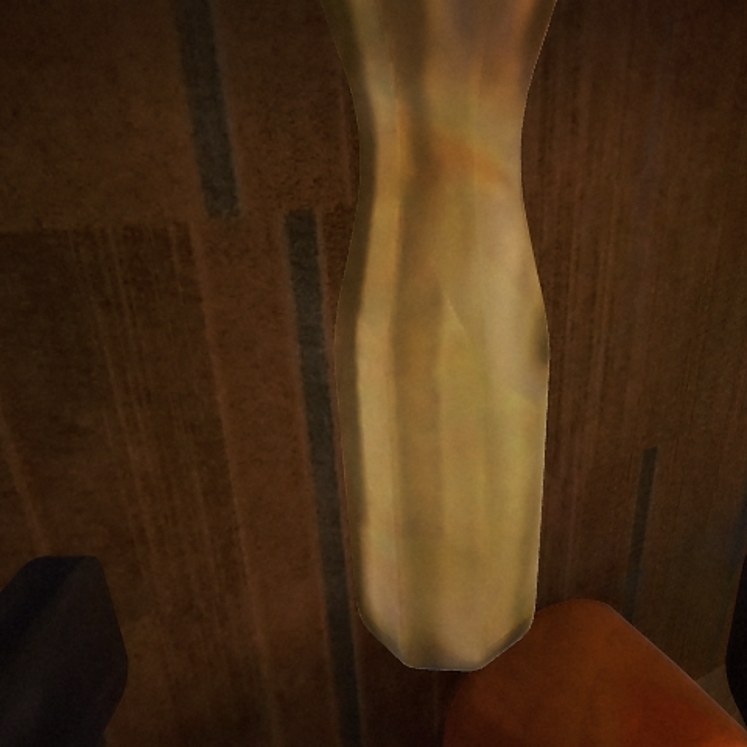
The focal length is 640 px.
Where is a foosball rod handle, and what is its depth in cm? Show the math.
Location: (438, 508)
Edge pixels: (334, 335), (549, 335)
Size in the image = 549 - 334 = 215 px
True size ≈ 3.2 cm
Distance from the camera = focal length · true size / size in the image = 640 · 3.2 / 215 = 9.5 cm
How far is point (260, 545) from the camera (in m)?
1.049
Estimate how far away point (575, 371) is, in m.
1.267
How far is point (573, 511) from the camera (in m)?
1.416
